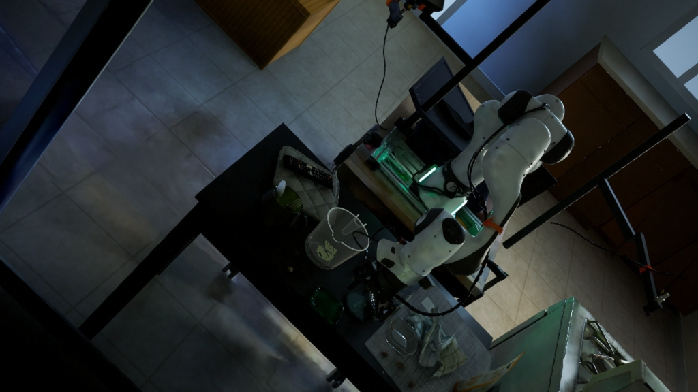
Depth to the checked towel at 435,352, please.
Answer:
191 centimetres
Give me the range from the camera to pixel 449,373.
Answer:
201 centimetres
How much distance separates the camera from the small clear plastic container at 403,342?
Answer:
195 centimetres
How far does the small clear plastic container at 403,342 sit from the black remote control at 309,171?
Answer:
53 centimetres
